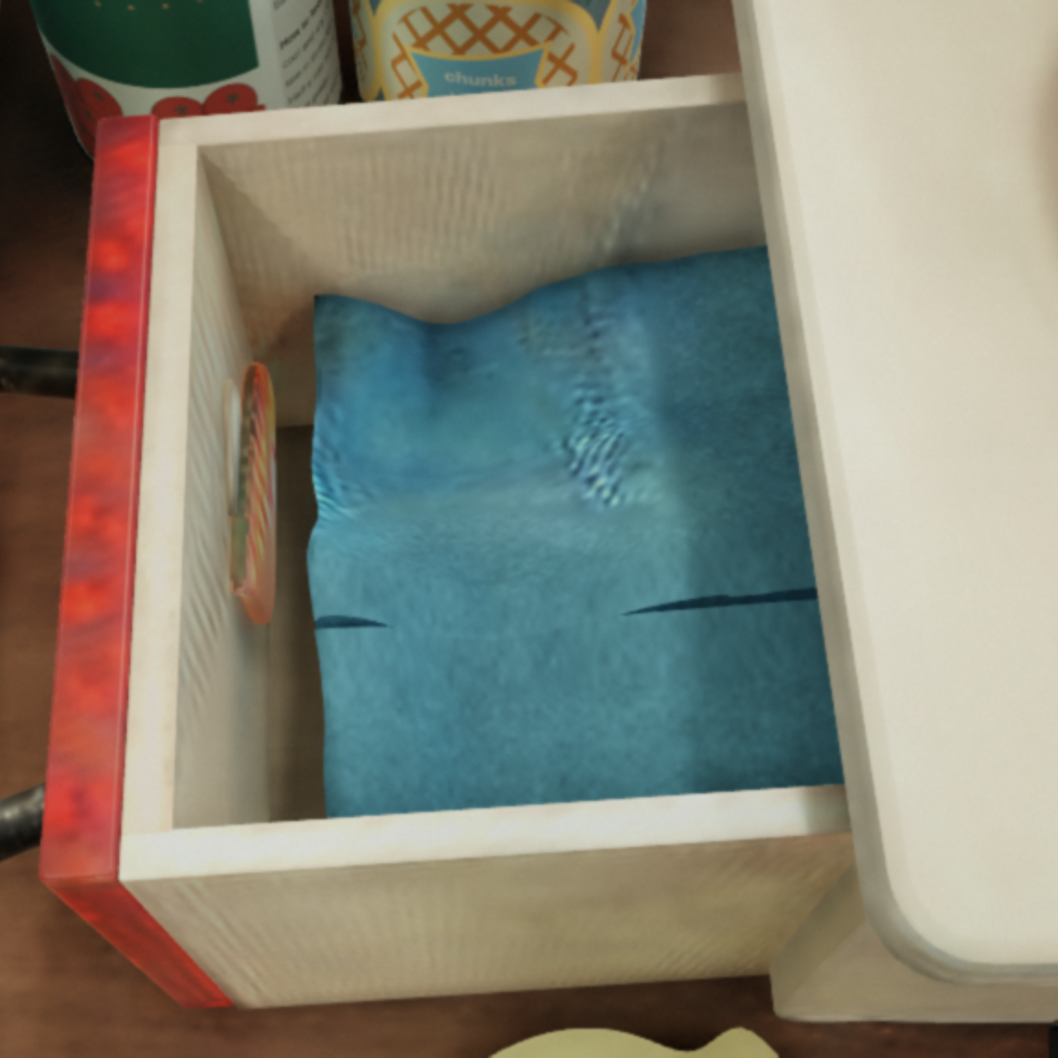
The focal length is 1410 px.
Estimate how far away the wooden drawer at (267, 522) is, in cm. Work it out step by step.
Physical span ≈ 13.2 cm
Edge pixels: (239, 114), (302, 1004)
Span in pixels = √((302 − 239)² + (1004 − 114)²) = 892 px
Distance from the camera = focal length × physical span ÷ span in pixels = 1410 × 13.2 ÷ 892 = 20.9 cm
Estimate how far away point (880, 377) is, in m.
0.16
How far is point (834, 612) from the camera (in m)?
0.15
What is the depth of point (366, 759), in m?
0.20
